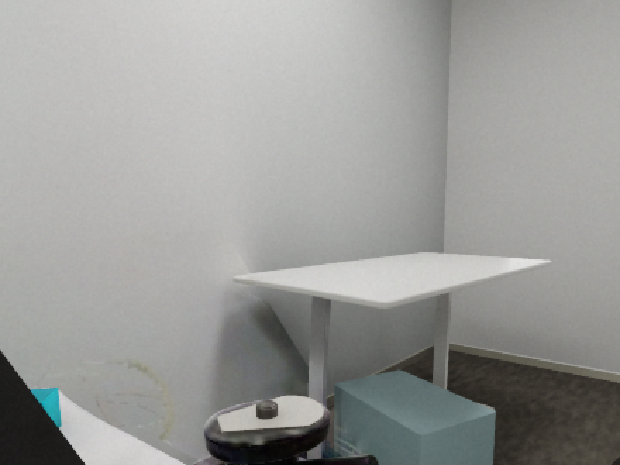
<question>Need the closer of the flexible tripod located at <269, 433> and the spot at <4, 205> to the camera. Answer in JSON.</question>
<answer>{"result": "flexible tripod located at <269, 433>"}</answer>
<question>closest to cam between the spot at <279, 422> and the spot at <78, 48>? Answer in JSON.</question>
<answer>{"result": "spot at <279, 422>"}</answer>
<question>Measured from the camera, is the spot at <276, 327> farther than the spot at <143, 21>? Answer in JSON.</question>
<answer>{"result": true}</answer>
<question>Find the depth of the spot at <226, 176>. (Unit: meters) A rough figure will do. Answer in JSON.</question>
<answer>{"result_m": 1.7}</answer>
